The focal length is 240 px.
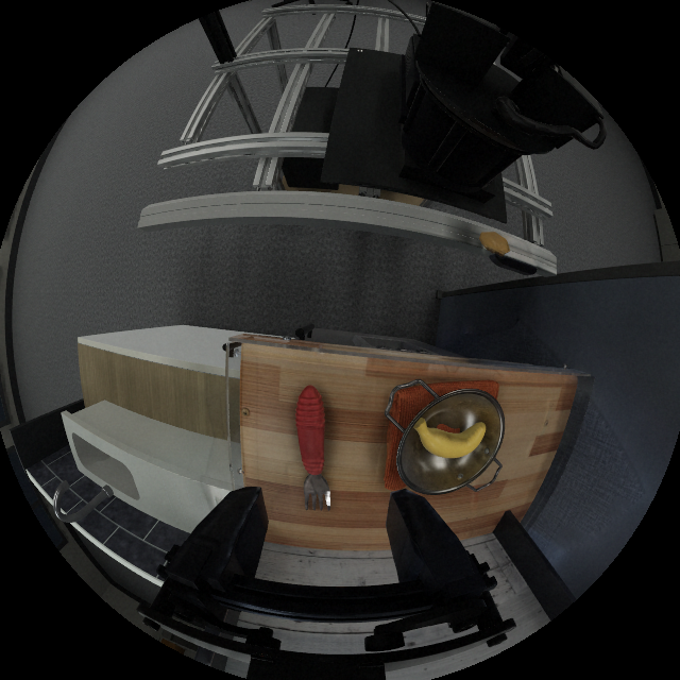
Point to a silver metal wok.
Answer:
[462, 414]

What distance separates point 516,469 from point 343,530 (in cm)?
22.0

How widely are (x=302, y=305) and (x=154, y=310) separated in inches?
24.32

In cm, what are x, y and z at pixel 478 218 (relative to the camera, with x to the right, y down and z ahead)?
(54.0, -47.4, 75.4)

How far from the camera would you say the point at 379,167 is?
0.554 feet

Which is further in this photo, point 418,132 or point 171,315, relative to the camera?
point 171,315

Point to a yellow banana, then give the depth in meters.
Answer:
(461, 446), 0.168 meters

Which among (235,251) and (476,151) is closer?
(476,151)

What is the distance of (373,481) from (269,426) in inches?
4.44

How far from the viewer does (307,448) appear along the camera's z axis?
182mm

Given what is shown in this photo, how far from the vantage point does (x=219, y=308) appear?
2.538ft

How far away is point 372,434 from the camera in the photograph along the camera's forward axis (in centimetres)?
20.0

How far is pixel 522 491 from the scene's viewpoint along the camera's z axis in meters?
0.22

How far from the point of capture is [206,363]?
0.31 metres

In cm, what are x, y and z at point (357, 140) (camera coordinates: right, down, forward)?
(1.6, -18.2, 16.8)

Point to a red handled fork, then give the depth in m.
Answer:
(307, 436), 0.181 m

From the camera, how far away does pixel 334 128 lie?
0.545 ft

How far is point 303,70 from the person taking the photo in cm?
17.2

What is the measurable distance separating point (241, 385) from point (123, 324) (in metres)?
1.05

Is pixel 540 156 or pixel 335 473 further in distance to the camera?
pixel 540 156
